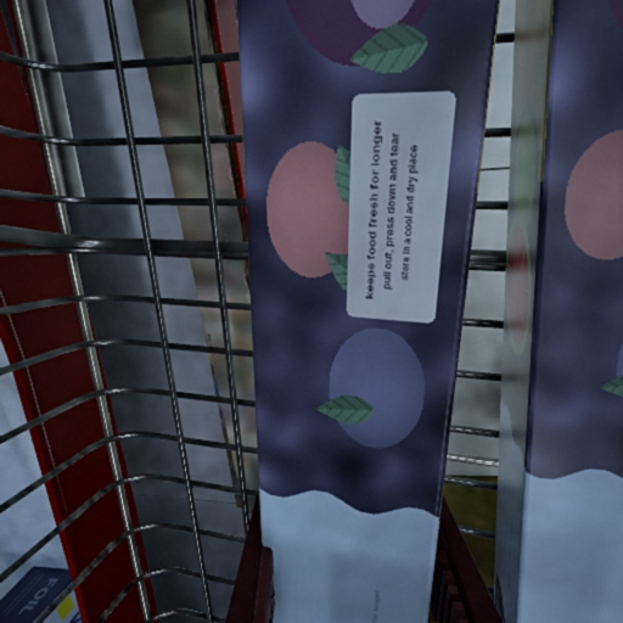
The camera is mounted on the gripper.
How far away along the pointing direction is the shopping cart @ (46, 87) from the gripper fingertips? 8.5 cm
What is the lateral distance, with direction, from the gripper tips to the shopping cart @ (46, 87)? 11.2 cm left
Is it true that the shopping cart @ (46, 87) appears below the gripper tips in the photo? no
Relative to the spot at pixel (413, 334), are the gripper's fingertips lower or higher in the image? lower
